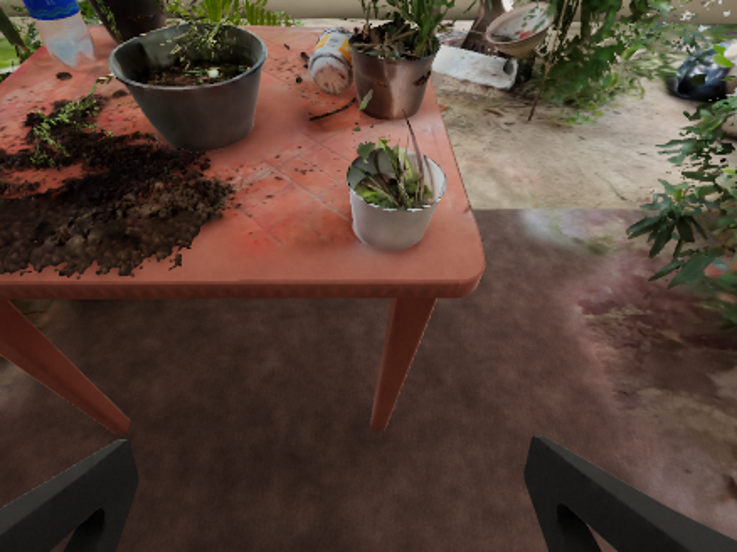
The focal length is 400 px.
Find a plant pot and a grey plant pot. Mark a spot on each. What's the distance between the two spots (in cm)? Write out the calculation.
Plant pot: at (397, 76), depth ≈ 62.6 cm
Grey plant pot: at (172, 110), depth ≈ 56.2 cm
Gap across the image ≈ 33.3 cm
Depth gap = 62.6 - 56.2 = 6.4 cm
Total distance = √(gap across the image² + depth gap²) = √(33.3² + 6.4²) = 33.9 cm
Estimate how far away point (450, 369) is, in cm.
119.4
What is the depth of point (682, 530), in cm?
6.2
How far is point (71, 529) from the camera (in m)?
0.078
